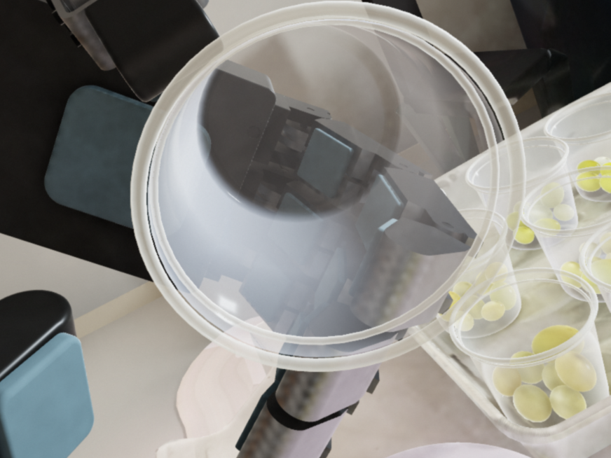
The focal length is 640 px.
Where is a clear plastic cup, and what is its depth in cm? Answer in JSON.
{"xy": [339, 111], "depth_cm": 17.7}
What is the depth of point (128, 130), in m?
0.259
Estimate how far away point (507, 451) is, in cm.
29.0
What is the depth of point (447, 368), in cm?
35.6
